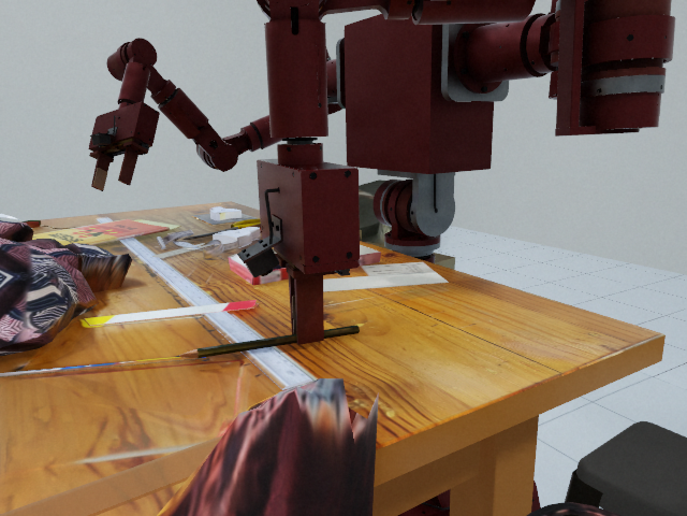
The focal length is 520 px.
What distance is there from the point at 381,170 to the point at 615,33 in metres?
0.714

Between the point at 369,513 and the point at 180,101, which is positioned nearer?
the point at 369,513

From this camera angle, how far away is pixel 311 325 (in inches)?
17.62

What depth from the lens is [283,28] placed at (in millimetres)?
376

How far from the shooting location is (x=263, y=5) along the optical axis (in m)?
0.416

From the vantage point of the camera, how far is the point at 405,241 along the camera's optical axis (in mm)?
1095

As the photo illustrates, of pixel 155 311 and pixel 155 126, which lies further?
pixel 155 126

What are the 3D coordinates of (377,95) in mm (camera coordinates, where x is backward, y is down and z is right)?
(-1054, -331, 69)

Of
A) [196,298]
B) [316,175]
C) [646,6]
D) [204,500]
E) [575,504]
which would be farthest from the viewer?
[196,298]

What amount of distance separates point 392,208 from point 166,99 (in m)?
0.545

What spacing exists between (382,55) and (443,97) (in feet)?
0.625

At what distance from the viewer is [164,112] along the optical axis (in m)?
1.139

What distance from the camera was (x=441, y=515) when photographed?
3.937ft

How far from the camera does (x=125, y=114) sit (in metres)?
0.990

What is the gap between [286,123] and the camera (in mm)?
394

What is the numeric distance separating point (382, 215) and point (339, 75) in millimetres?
329

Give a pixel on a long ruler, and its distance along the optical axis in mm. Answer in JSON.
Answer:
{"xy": [190, 294], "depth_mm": 599}

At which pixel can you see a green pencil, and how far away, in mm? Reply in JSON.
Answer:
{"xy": [201, 352], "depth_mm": 425}

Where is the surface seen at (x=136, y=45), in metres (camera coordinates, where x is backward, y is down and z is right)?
(-1.047, -0.429, -0.418)
